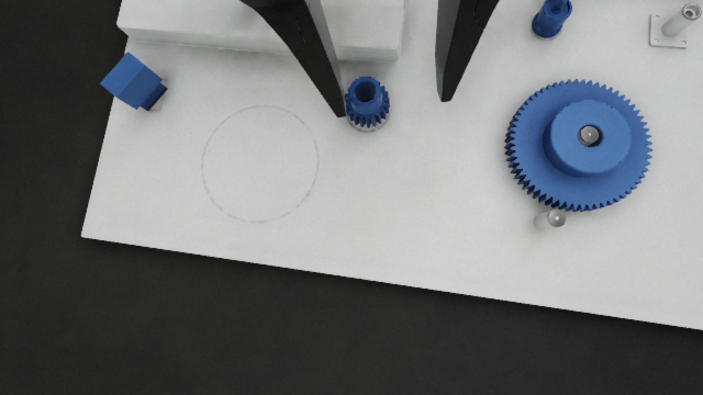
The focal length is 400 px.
I'd like the distance from the camera to the surface at (551, 318). Use meters. No need to be exact. 0.19
I need the actual distance from the surface at (576, 245) to the surface at (214, 329), not the on-screen one. Use meters. No need to be exact. 0.18
What distance separates the surface at (576, 245) from the camera (meters)? No need to be exact. 0.19
Any idea how far the surface at (551, 318) is from the surface at (162, 341) (meters)? No need to be exact. 0.19
What's the z-distance of the surface at (162, 341) from the camera (meters)? No need to be exact. 0.21
